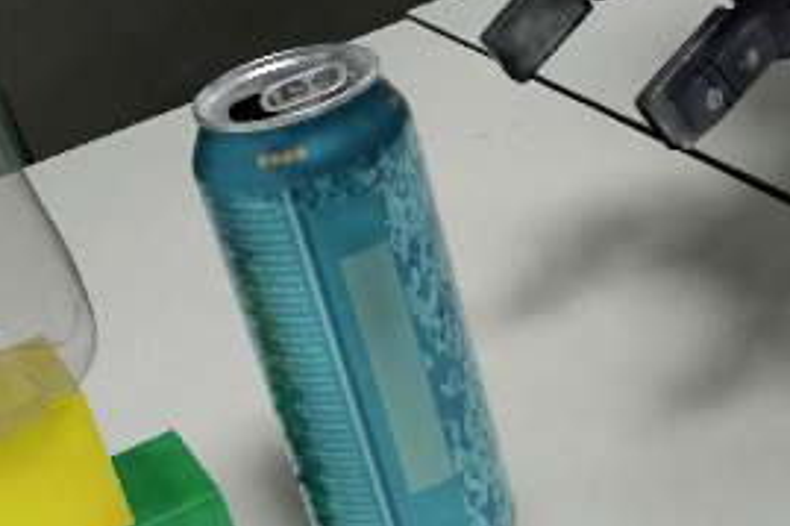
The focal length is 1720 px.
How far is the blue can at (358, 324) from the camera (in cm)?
50.2
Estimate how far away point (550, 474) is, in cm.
58.5
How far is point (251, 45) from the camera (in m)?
2.016
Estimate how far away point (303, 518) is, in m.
0.597
